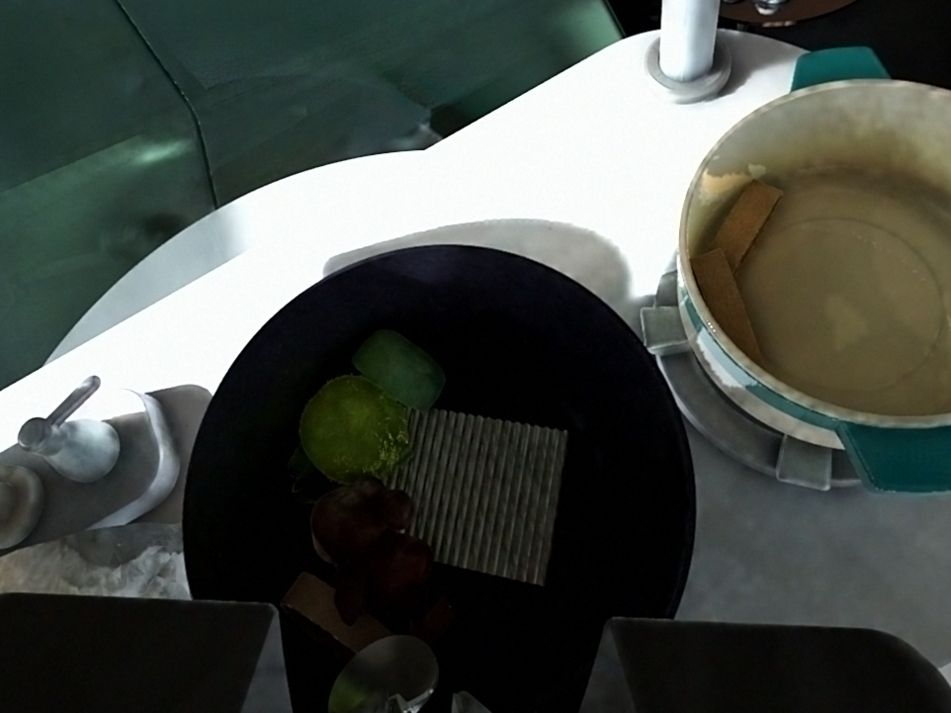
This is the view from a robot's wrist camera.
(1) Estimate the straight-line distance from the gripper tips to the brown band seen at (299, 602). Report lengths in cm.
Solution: 14 centimetres
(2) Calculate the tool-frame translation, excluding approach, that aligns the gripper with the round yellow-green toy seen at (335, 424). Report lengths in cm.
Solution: 4 centimetres left; 4 centimetres down
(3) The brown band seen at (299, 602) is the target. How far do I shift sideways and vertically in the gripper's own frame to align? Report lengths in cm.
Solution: 5 centimetres left; 8 centimetres down
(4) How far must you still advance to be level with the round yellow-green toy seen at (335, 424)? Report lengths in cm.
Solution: 15 centimetres
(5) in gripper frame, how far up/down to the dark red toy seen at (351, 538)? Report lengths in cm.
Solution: 6 centimetres down
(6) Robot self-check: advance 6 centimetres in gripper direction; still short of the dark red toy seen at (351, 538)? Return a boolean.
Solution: true
